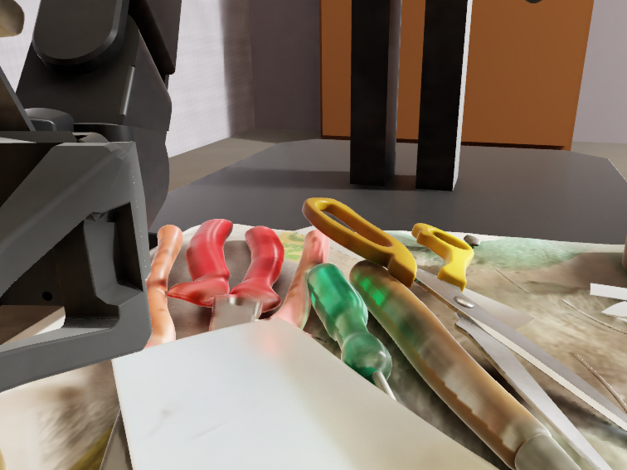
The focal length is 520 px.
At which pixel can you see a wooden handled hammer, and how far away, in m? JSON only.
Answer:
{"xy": [540, 453], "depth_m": 0.165}

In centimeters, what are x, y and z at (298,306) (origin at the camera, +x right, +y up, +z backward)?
(-0.7, -3.6, -26.3)

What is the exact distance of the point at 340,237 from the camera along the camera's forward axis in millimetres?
298

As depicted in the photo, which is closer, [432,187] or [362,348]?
[362,348]

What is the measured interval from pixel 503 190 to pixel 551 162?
0.709 feet

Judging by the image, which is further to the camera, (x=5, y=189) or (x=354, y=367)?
(x=354, y=367)

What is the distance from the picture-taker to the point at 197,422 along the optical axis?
184 millimetres

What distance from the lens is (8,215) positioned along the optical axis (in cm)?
12.7

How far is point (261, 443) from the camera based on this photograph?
6.84 inches

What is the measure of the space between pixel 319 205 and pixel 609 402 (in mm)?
198

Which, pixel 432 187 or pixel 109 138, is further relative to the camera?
pixel 432 187

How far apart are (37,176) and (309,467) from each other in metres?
0.117

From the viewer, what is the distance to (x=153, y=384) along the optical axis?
20.3 centimetres

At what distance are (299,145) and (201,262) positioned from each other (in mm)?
764

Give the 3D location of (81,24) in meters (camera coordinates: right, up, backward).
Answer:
(-0.114, 0.104, -0.256)

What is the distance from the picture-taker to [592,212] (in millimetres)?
610

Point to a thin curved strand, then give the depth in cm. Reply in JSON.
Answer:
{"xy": [624, 406], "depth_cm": 20.5}

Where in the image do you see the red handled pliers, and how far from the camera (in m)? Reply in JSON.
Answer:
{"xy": [240, 312], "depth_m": 0.257}

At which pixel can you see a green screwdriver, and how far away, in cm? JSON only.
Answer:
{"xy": [366, 354], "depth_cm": 21.1}

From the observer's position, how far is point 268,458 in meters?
0.167

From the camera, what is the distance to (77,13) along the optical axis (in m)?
0.259

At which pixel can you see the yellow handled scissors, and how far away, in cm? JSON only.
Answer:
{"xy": [386, 254], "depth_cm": 28.5}
